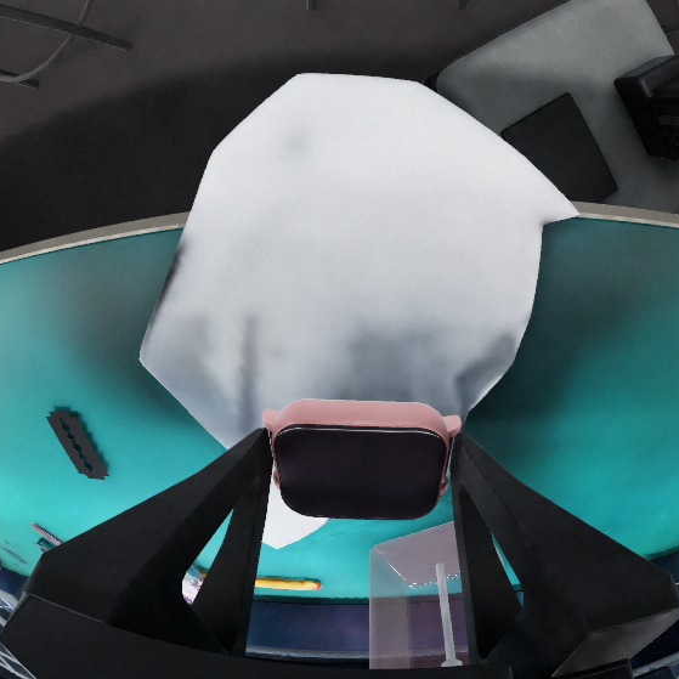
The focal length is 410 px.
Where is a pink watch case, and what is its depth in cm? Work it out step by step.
Position in the image: (311, 441)
Edges: (273, 457), (448, 463)
Apparent size = √((448 − 273)² + (463 − 457)²) = 175 px
Actual size ≈ 4.6 cm
Distance = focal length × actual size ÷ apparent size = 410 × 4.6 ÷ 175 = 10.8 cm
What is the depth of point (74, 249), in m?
0.113
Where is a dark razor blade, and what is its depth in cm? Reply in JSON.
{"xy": [98, 467], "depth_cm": 16.0}
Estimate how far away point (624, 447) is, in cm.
16.2
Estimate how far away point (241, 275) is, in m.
0.116
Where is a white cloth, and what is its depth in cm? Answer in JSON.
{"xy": [272, 265], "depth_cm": 11.5}
